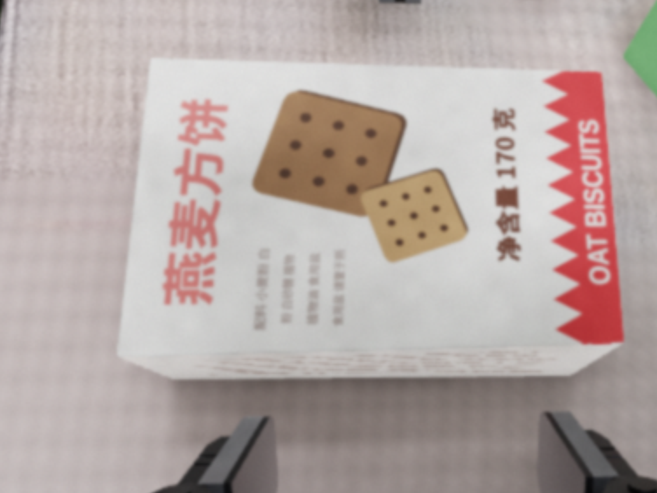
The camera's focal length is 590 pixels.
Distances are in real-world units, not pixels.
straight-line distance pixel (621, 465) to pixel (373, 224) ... 10 cm
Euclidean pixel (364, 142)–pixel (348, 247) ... 4 cm
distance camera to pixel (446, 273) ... 17 cm
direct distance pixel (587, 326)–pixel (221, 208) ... 12 cm
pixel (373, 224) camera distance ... 18 cm
